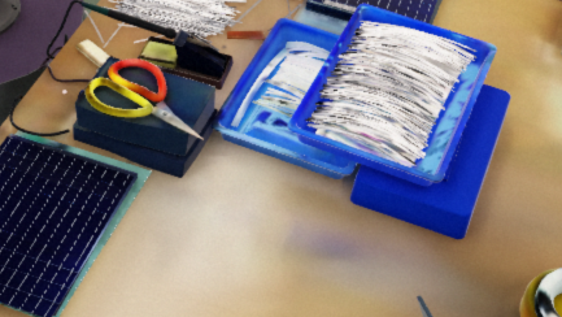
- From this vantage point, how far off is the spot at (242, 217)?
- 1.53 metres
- I want to know how far the dark soldering station at (191, 101) is from the camera.
- 1.56 metres
- The spot at (469, 276) is how far from the dark soldering station at (191, 101)?
- 0.48 metres
